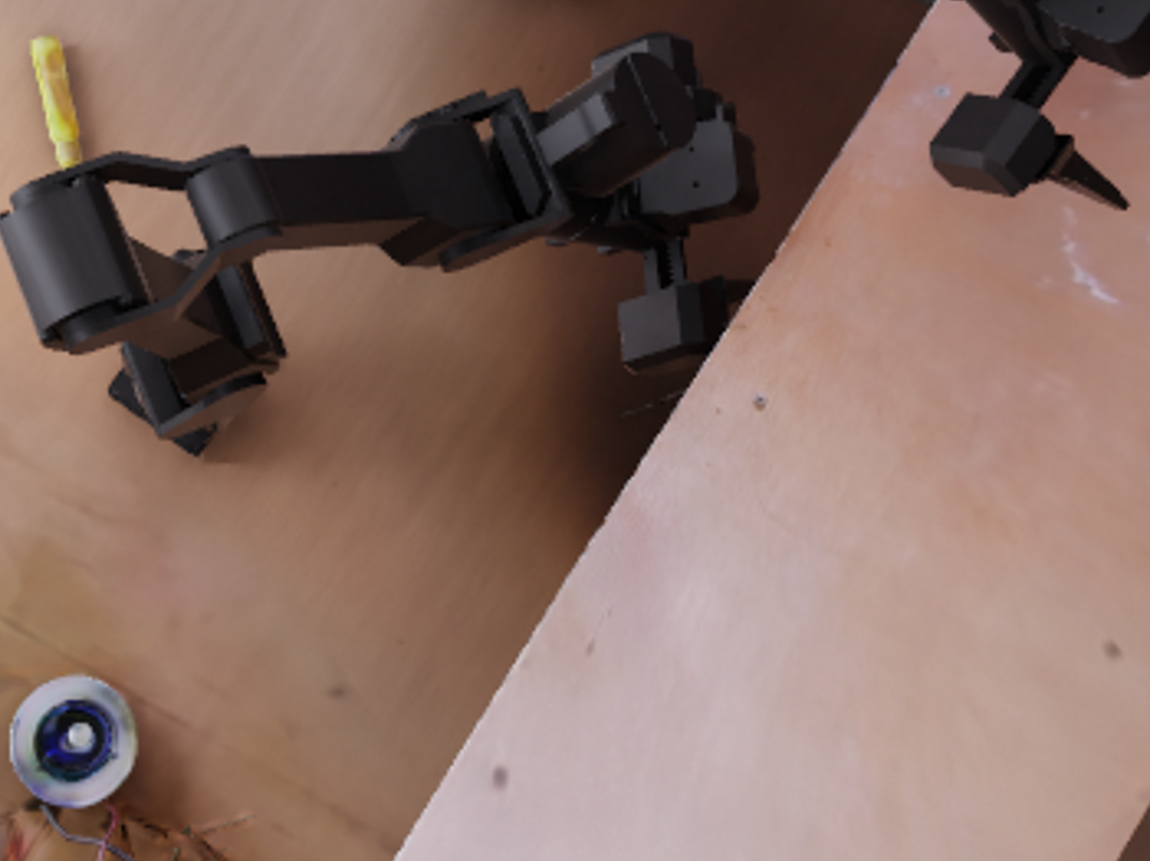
<question>depth from camera for the small round white rimmed speaker at [73, 737]
In feet, please.</question>
<answer>7.0</answer>
<question>Quick check: the small round white rimmed speaker at [73, 737] wider than 0.2 ft?</question>
<answer>Yes</answer>
